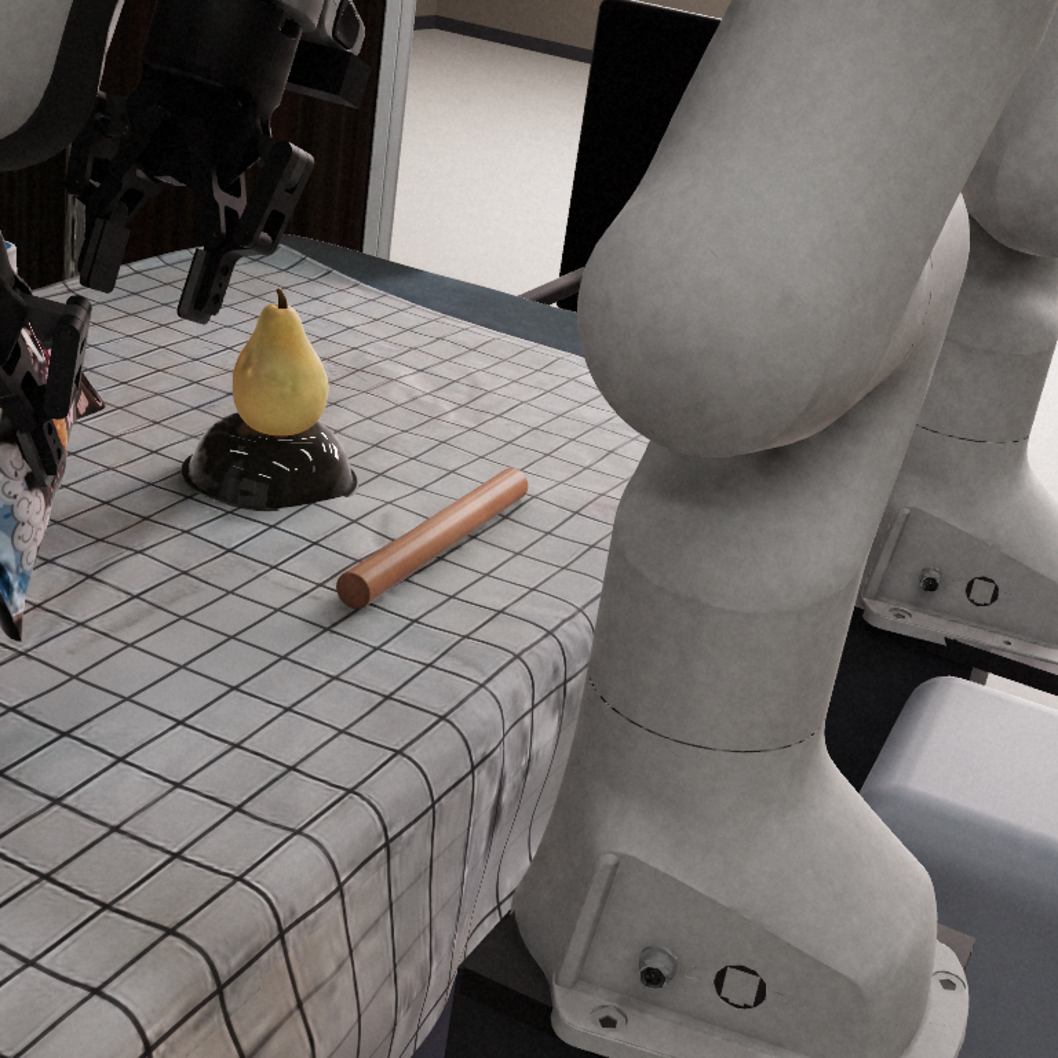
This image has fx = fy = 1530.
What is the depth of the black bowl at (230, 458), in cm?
117.3
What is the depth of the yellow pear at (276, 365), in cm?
113.5
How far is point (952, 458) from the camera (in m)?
1.082
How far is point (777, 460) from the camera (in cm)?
64.9
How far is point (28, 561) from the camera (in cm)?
78.8
